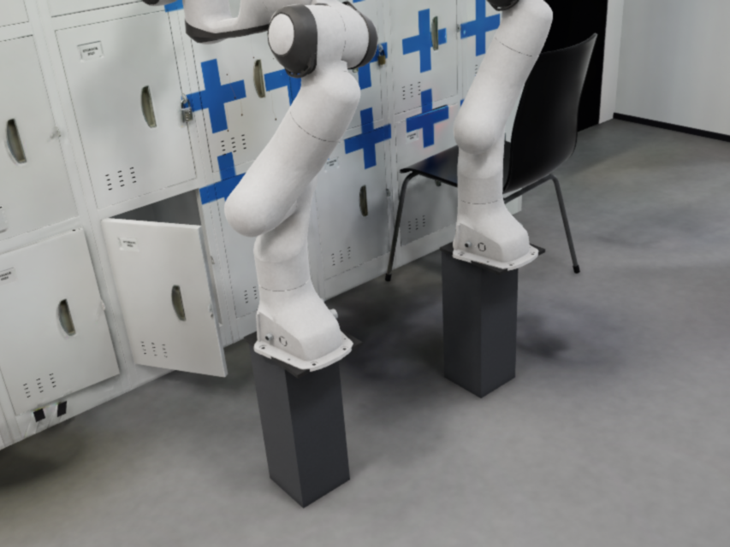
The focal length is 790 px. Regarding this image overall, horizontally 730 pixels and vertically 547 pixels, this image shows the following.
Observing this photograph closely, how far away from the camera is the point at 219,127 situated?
7.280 feet

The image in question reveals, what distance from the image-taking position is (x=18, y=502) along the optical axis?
1918mm

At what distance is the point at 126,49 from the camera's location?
6.479 ft

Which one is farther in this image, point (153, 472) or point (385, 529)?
point (153, 472)

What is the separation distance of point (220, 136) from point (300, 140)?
863 millimetres

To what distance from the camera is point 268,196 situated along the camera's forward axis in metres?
1.473

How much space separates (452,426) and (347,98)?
101.7 centimetres

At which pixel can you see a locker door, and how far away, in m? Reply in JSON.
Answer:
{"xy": [434, 22], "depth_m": 2.634}

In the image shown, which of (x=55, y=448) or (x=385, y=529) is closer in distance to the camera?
(x=385, y=529)

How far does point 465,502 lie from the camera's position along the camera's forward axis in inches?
72.12

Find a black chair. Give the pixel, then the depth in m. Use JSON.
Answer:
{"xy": [527, 164], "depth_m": 2.318}

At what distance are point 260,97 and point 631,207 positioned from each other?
1.679 m

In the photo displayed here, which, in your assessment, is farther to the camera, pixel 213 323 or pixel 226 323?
pixel 226 323

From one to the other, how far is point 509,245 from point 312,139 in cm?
69.8

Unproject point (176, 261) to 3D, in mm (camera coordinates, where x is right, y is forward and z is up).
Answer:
(-492, 2058, 30)

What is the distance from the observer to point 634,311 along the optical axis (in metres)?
2.518

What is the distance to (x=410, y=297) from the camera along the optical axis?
2.691m

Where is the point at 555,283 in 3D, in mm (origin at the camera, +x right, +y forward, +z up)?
(646, 2710, -33)

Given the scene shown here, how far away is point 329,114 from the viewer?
4.573ft
